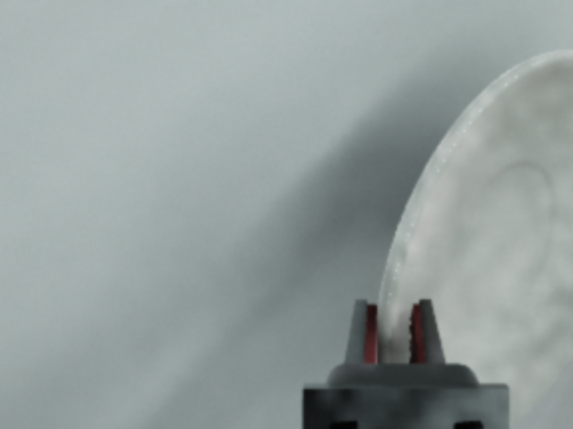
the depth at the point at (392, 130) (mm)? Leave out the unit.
211
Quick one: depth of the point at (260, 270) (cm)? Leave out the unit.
19.8
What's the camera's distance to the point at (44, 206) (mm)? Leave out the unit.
153
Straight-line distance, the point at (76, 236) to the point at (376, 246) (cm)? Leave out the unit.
11.0
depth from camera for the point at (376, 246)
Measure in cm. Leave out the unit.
22.6
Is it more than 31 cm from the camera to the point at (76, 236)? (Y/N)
N
